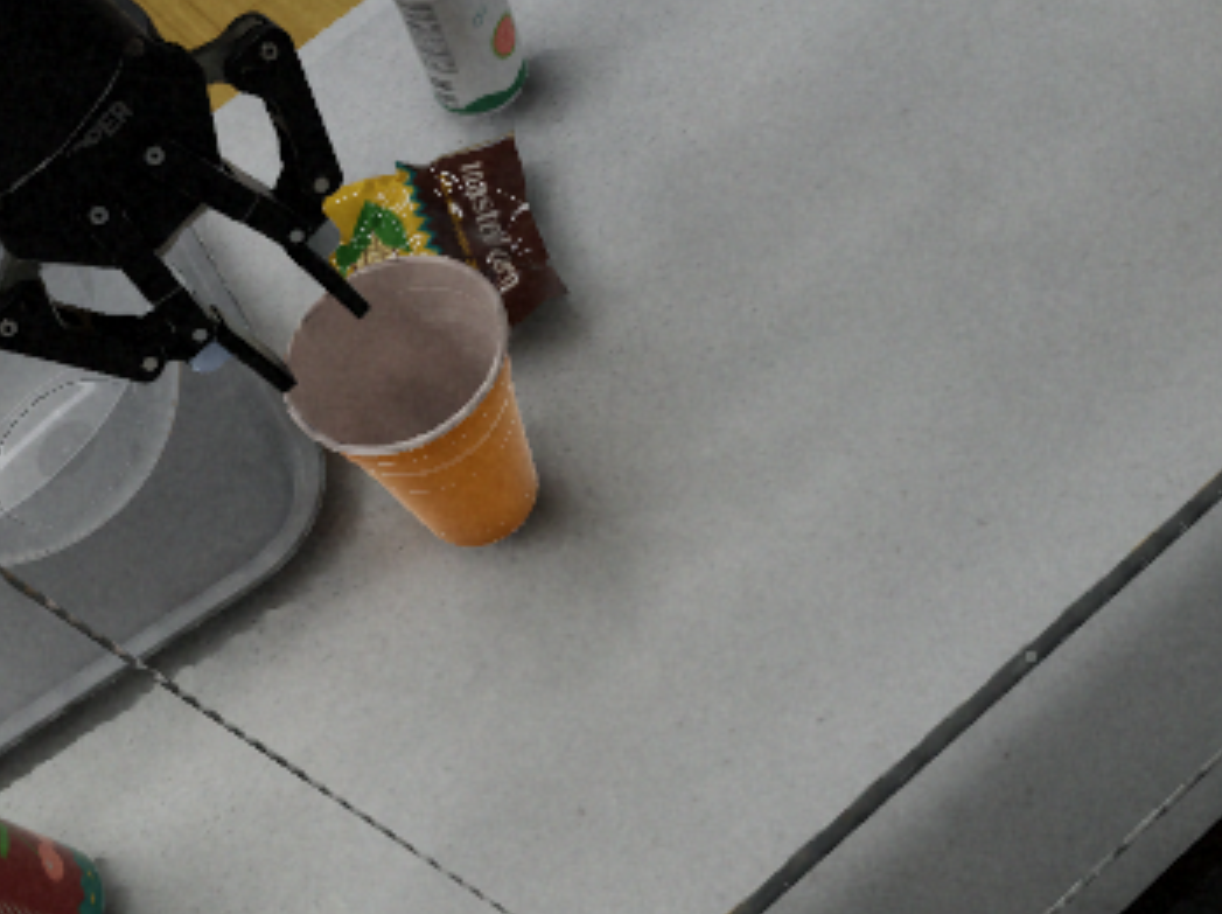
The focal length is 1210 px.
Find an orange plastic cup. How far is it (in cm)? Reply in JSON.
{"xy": [432, 453], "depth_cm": 44.9}
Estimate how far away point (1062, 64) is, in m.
0.586
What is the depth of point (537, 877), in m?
0.461
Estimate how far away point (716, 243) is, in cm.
59.1
